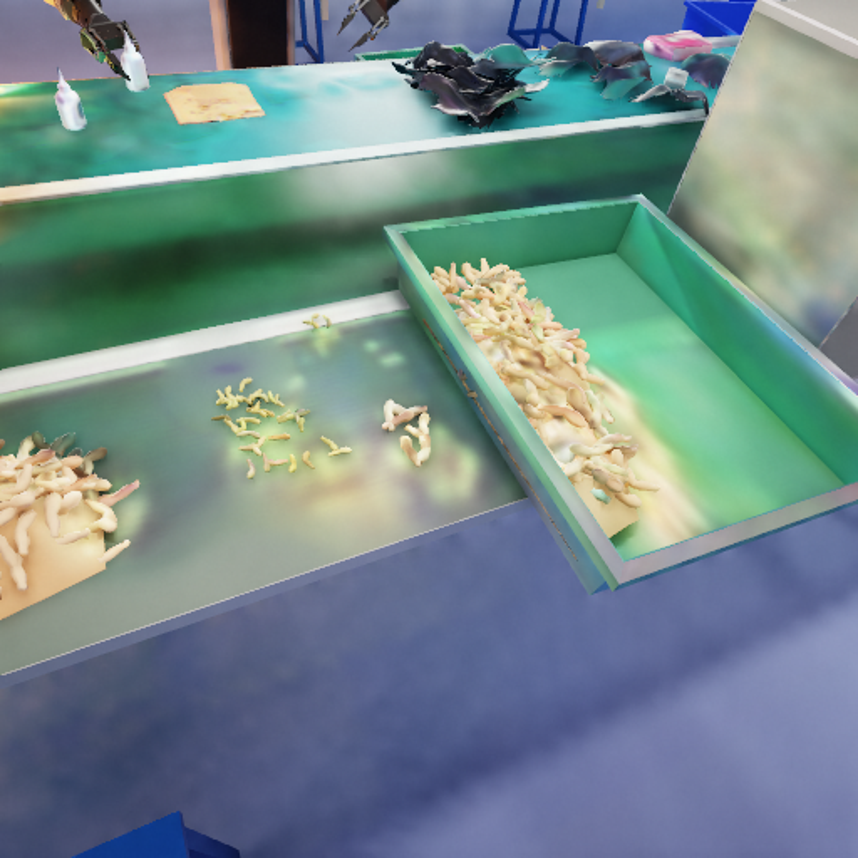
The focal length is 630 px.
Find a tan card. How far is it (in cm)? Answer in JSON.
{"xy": [188, 101], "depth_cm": 125.4}
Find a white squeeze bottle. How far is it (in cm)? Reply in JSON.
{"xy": [138, 76], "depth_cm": 115.8}
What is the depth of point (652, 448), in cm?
77.2
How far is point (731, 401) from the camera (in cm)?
84.1
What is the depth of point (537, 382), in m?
0.742
